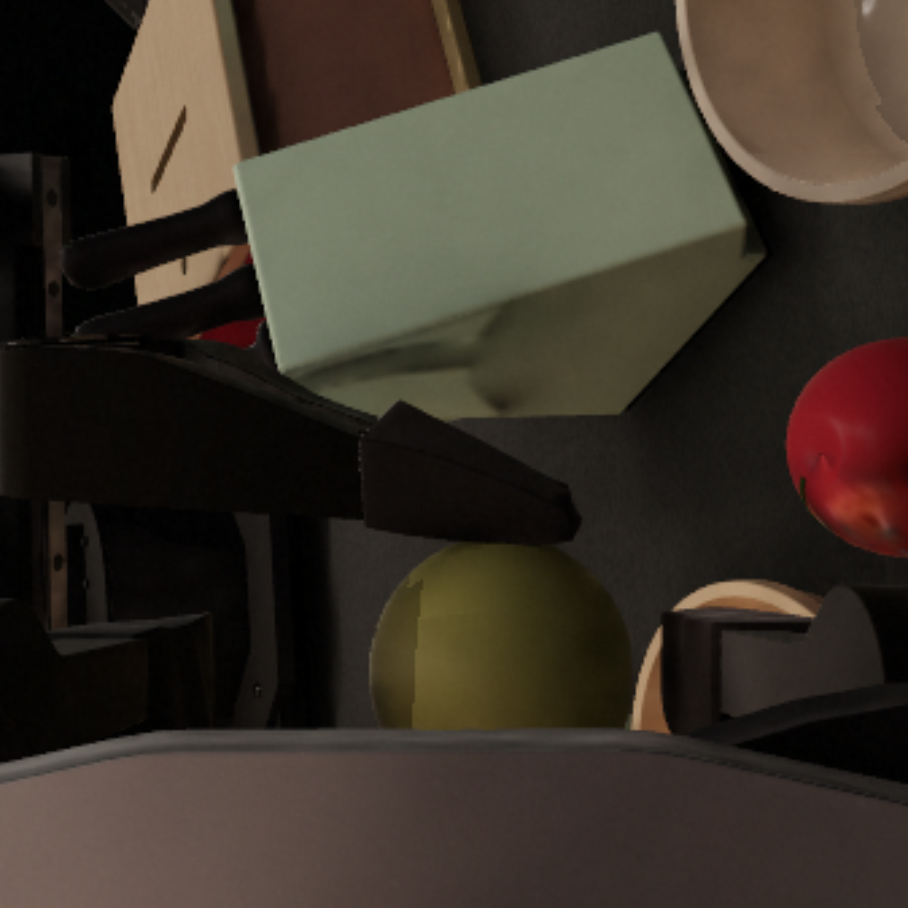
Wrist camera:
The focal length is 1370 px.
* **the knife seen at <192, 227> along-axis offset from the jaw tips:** 22 cm.
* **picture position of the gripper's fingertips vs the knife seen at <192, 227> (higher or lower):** Lower.
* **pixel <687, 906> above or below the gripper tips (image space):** Below.
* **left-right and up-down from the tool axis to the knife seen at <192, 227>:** Left 8 cm, up 7 cm.
